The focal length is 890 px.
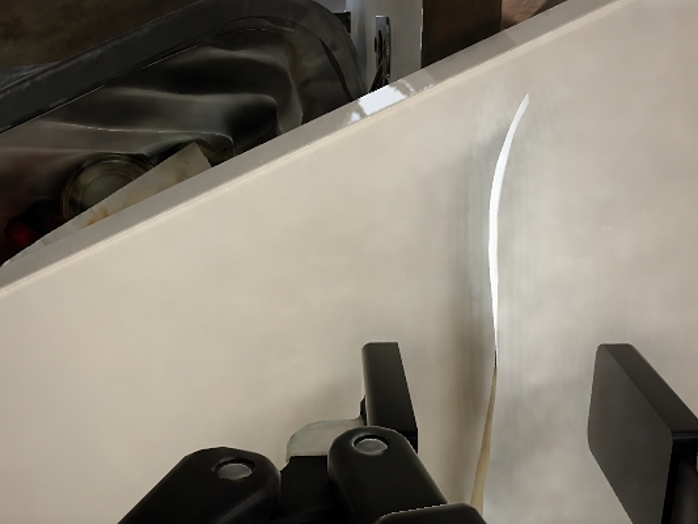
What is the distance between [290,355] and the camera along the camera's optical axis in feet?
0.600

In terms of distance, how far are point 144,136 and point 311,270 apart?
0.500 metres

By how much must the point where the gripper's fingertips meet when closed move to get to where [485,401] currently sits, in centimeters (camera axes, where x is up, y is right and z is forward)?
(-0.5, 0.2, 1.8)

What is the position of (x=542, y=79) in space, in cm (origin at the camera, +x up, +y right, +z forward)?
(3.5, 3.7, 16.9)

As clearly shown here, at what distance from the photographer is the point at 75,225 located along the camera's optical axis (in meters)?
0.637

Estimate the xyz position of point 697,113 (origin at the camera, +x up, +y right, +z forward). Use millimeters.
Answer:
(29, 67, 171)

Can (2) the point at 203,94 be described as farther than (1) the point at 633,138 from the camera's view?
Yes

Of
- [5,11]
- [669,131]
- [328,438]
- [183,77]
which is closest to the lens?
[328,438]

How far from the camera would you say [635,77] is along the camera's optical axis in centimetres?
16.9

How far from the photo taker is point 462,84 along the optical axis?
6.64 inches

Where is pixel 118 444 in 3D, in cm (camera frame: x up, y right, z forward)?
(-3.9, -4.9, 18.8)

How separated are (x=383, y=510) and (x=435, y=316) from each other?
8.0 centimetres

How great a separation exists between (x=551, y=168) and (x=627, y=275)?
1.09 inches

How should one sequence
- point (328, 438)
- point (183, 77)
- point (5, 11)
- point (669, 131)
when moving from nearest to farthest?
1. point (328, 438)
2. point (669, 131)
3. point (183, 77)
4. point (5, 11)

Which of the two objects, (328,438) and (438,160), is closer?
(328,438)

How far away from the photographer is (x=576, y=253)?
7.02 inches

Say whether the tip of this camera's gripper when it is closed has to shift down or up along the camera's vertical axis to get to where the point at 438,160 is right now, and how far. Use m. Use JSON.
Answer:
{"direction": "up", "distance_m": 0.044}

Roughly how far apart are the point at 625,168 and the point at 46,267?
116 millimetres

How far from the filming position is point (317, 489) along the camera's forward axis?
120 mm

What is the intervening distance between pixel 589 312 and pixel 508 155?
0.122ft

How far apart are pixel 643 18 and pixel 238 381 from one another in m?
0.107

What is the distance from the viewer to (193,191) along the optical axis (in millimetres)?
184

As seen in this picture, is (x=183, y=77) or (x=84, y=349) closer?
(x=84, y=349)

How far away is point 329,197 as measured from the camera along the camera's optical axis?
0.174 metres

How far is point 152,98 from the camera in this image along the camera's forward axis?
52.7 centimetres

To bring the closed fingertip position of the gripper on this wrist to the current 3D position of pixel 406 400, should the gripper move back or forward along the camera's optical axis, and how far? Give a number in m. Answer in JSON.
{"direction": "back", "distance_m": 0.030}

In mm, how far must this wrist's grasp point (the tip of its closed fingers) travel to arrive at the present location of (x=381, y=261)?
33
